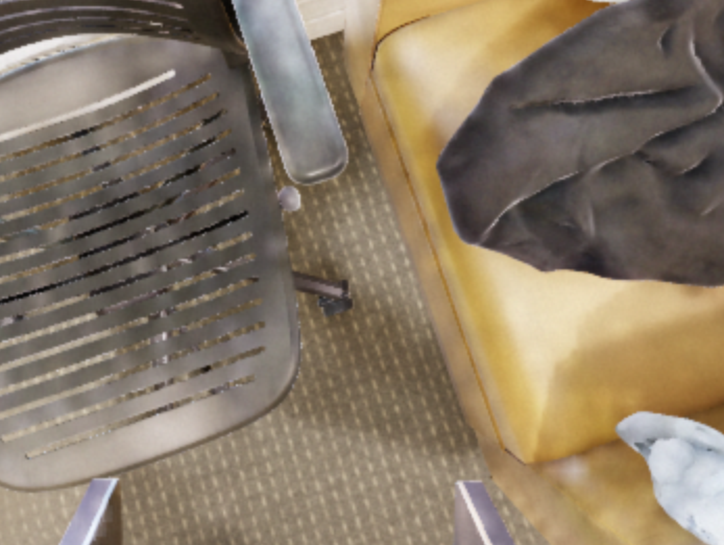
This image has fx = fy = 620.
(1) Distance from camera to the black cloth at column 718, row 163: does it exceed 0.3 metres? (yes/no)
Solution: Yes.
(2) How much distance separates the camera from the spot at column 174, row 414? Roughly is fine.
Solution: About 0.70 metres from the camera.
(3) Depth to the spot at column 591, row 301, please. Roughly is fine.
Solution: 0.75 metres, roughly.
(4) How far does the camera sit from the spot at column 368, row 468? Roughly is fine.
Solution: 1.16 metres, roughly.
